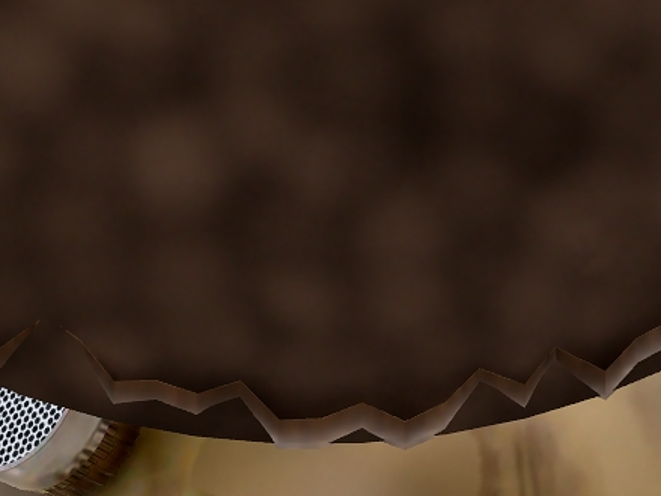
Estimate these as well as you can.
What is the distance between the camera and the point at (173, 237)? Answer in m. I'd estimate 0.048 m.
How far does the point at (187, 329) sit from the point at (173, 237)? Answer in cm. Estimated: 0.5 cm.
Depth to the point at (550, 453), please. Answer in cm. That's 46.9 cm.
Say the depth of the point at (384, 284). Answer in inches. Estimated at 1.9 in.
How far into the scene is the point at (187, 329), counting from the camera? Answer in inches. I'd estimate 1.9 in.
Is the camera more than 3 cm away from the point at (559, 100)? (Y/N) Y
